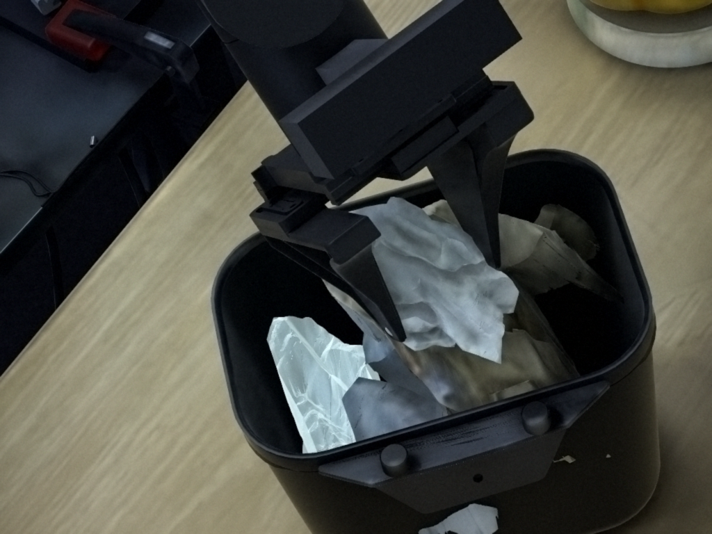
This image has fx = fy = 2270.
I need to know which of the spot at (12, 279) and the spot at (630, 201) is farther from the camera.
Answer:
the spot at (12, 279)
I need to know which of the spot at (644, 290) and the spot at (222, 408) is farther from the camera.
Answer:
the spot at (222, 408)
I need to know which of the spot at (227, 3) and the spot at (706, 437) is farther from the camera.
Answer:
the spot at (706, 437)
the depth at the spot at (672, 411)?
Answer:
1140 millimetres
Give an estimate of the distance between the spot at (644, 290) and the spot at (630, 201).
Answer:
231 millimetres
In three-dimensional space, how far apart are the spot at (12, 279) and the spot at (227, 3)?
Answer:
1452 millimetres
